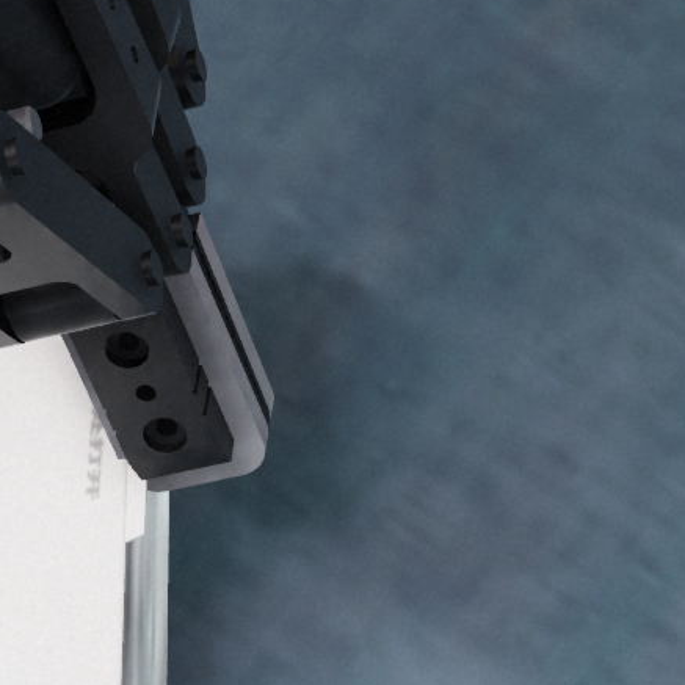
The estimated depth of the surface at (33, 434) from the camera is 0.499 m.
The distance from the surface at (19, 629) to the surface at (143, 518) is 0.024 m.
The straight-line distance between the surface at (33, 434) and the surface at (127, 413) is 0.024 m.
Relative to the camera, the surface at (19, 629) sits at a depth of 0.488 m.
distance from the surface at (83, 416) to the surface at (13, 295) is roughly 0.053 m
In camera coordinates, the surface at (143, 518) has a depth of 0.491 m.
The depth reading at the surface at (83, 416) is 0.499 m.
